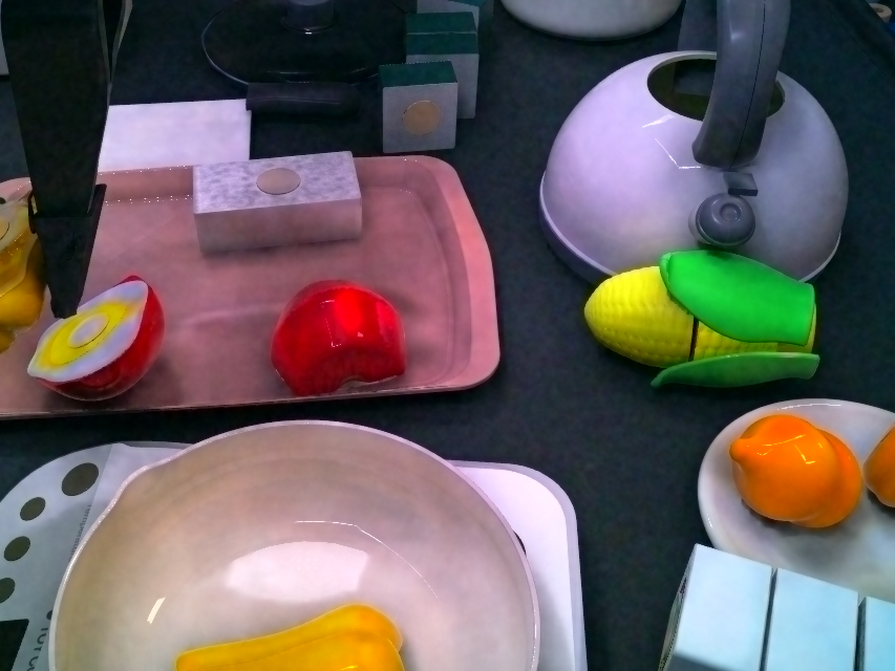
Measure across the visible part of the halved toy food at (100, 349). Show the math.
Real span ~ 4.9 cm
Edges: (45, 385), (163, 310)
Span in the image = sqrt((163 - 45)**2 + (385 - 310)**2) = 140 px
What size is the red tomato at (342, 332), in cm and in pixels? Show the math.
Real span ~ 5.0 cm
Edges: (270, 347), (400, 321)
Span in the image = sqrt((400 - 270)**2 + (347 - 321)**2) = 133 px
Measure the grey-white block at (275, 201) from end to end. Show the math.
Real span ~ 7.1 cm
Edges: (193, 209), (360, 193)
Span in the image = sqrt((360 - 193)**2 + (209 - 193)**2) = 168 px
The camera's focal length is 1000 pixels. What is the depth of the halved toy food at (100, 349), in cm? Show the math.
Distance from the camera = focal length * real span / span in the image = 1000 * 4.9 / 140 = 35.0 cm
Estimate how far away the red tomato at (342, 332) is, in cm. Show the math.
Distance from the camera = focal length * real span / span in the image = 1000 * 5.0 / 133 = 37.6 cm
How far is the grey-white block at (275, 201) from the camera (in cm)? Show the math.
Distance from the camera = focal length * real span / span in the image = 1000 * 7.1 / 168 = 42.3 cm
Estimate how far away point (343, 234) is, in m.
0.438
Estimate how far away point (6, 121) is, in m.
0.521
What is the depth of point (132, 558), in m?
0.273
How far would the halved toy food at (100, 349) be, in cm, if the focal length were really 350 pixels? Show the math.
Distance from the camera = focal length * real span / span in the image = 350 * 4.9 / 140 = 12.3 cm
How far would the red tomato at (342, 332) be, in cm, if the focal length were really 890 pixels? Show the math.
Distance from the camera = focal length * real span / span in the image = 890 * 5.0 / 133 = 33.5 cm
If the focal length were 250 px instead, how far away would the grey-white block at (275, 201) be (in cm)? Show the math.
Distance from the camera = focal length * real span / span in the image = 250 * 7.1 / 168 = 10.6 cm
